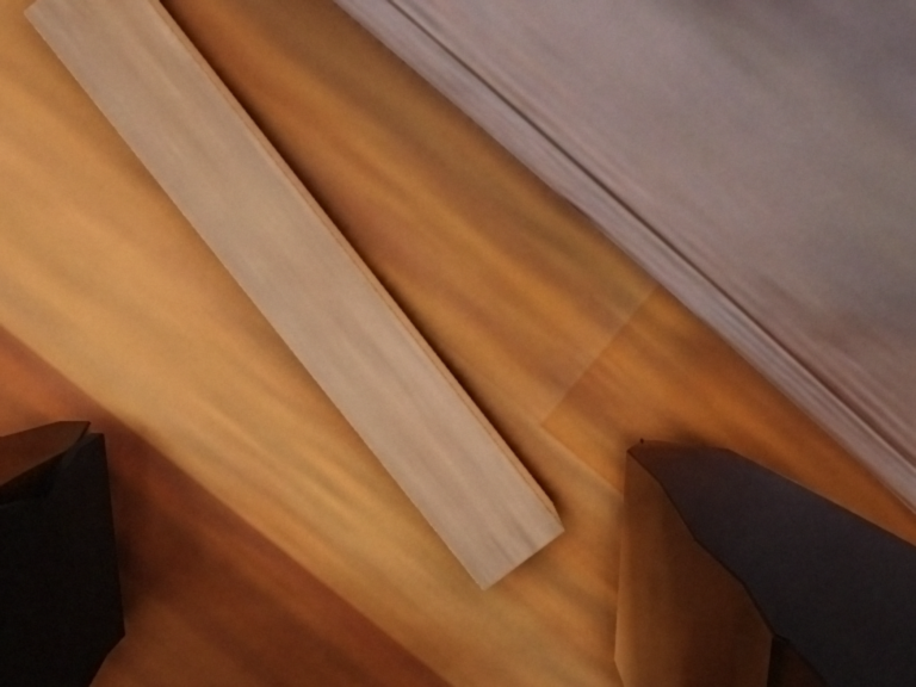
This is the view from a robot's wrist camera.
Camera view: the surface at <569, 416> left or right of the gripper?
right
Camera view: the surface at <146, 388> left or right of the gripper?
left
Q: fingertip offset to the surface at <313, 416> in gripper frame in mm? Positive means left and down and forward.
7, -12, 7
Tell me how much farther the gripper must advance to line up with the surface at <569, 416>. Measure in mm.
7
